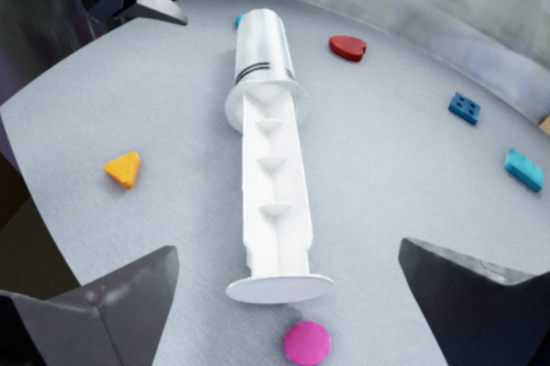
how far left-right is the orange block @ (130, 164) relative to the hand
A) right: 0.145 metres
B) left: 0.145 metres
B)
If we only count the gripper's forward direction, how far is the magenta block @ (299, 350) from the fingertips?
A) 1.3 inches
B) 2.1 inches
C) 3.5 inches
B)
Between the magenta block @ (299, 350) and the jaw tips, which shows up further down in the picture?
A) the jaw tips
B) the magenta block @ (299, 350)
B)
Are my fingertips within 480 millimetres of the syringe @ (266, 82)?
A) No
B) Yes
B)
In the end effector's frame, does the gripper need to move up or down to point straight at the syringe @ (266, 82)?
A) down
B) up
B)
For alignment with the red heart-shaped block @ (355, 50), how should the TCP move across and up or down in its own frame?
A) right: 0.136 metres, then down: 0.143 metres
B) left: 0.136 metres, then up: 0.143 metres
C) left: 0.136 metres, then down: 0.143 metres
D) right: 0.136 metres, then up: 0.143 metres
D)
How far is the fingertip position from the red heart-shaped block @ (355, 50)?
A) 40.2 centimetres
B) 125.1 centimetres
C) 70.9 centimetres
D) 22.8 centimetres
A)
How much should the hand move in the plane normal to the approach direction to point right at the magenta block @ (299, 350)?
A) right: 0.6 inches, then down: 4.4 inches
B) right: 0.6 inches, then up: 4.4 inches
A)
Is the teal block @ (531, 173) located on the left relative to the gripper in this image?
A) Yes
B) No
B)
